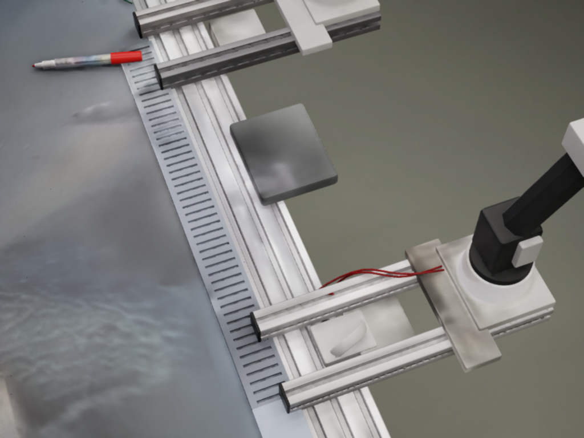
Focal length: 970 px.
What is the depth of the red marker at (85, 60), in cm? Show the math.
Actual size ≈ 16.2 cm
Opposite edges: (32, 66), (141, 55)
Size in pixels = √((141 - 32)² + (66 - 55)²) = 110 px
Depth = focal length × actual size / size in pixels = 970 × 16.2 / 110 = 142.9 cm
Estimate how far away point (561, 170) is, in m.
0.987
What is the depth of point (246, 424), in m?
1.138
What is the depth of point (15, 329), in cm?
120.7
